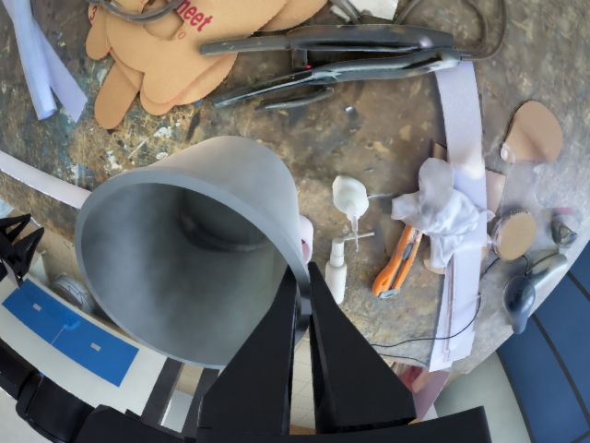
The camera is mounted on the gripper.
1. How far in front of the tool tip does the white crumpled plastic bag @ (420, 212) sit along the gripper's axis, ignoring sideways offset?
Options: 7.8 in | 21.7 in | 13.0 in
7.8 in
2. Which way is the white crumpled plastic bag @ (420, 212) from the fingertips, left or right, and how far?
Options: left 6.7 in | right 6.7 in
right 6.7 in
